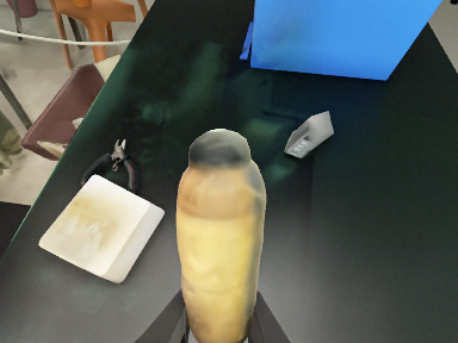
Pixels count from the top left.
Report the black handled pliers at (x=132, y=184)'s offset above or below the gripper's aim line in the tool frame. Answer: 50 millimeters down
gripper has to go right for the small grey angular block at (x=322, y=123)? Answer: yes
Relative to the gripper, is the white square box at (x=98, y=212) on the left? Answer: yes
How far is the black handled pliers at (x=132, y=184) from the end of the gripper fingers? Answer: 243 millimeters
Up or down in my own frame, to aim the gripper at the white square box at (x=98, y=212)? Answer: down
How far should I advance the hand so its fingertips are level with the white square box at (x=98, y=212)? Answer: 158 millimeters
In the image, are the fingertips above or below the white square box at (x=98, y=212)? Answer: below
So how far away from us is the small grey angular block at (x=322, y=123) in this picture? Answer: 383 millimeters
